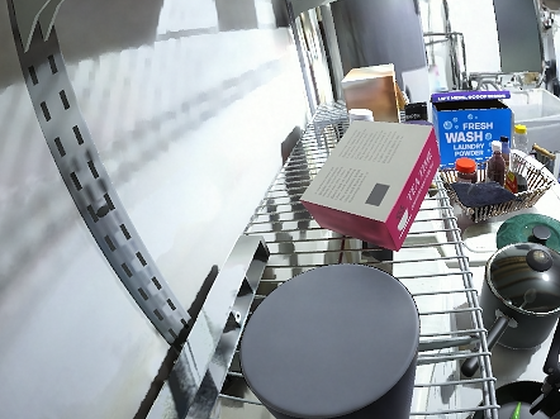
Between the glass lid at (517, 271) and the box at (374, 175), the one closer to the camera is the box.
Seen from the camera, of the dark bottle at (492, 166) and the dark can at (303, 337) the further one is the dark bottle.
